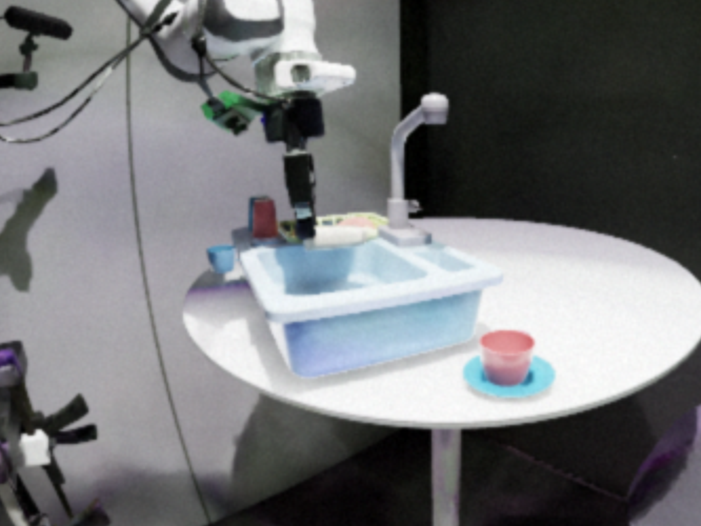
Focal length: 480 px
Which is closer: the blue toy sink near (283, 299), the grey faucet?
The blue toy sink

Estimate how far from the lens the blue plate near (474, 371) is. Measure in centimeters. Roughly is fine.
About 49 centimetres

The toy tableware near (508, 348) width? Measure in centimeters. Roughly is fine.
About 5 centimetres

